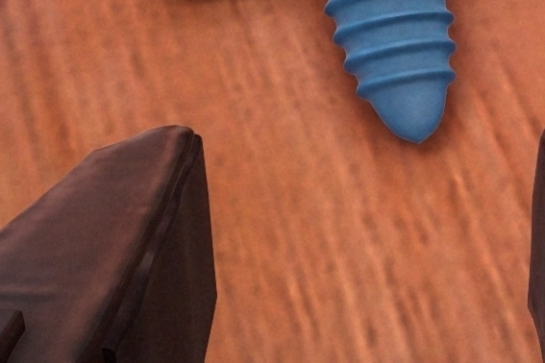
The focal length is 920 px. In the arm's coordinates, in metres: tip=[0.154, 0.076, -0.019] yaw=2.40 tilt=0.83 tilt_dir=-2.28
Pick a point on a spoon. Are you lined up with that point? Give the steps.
Spoon: pixel (399, 51)
Spot straight below the gripper: (392, 316)
Offset right in the image ≈ 0.001 m
Offset up in the image ≈ 0.042 m
Image right, in the arm's axes = (cos(yaw), sin(yaw)) = (cos(2.40), sin(2.40)) = (-0.737, 0.675)
Image up, in the arm's axes = (-sin(yaw), cos(yaw)) = (-0.675, -0.737)
Move = offset right × image right + offset up × image up = 0.001 × (-0.737, 0.675) + 0.042 × (-0.675, -0.737) = (-0.029, -0.030) m
New position = tip + move = (0.154, 0.076) + (-0.029, -0.030) = (0.125, 0.046) m
Distance to move = √((-0.029)² + (-0.030)²) = 0.042 m
Lined up (within 0.02 m)? 0.042 ≥ 0.02, so no
